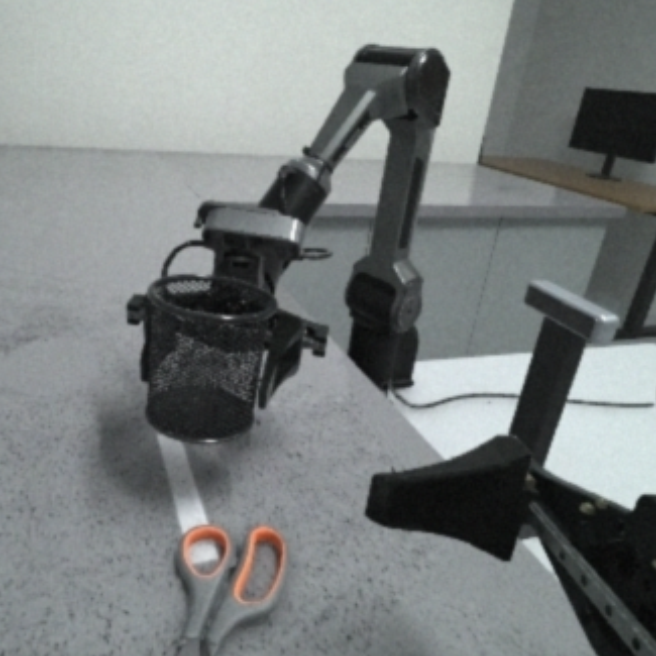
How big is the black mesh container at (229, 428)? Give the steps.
Real size ≈ 12.8 cm
Opposite edges: (210, 443), (213, 274)
Size in pixels = √((213 - 210)² + (443 - 274)²) = 169 px
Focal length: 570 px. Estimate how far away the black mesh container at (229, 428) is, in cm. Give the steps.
Distance from the camera = focal length × real size / size in pixels = 570 × 12.8 / 169 = 43.2 cm
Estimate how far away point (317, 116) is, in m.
2.195
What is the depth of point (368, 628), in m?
0.355
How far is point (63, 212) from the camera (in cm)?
117.7
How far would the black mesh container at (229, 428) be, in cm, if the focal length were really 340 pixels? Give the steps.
Distance from the camera = focal length × real size / size in pixels = 340 × 12.8 / 169 = 25.8 cm
